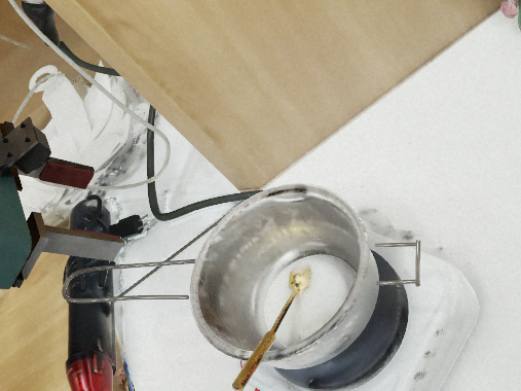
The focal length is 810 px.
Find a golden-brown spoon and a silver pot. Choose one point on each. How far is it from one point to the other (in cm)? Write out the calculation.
Golden-brown spoon: at (303, 283), depth ≈ 54.3 cm
Silver pot: at (297, 232), depth ≈ 56.0 cm
Offset in the image plane ≈ 3.3 cm
Depth offset = 56.0 - 54.3 = 1.7 cm
Total distance = √(offset in the image plane² + depth offset²) = √(3.3² + 1.7²) = 3.7 cm
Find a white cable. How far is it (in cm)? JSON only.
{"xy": [160, 172], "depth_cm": 70.2}
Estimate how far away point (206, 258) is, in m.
0.544
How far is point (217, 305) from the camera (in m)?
0.540
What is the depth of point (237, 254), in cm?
56.0
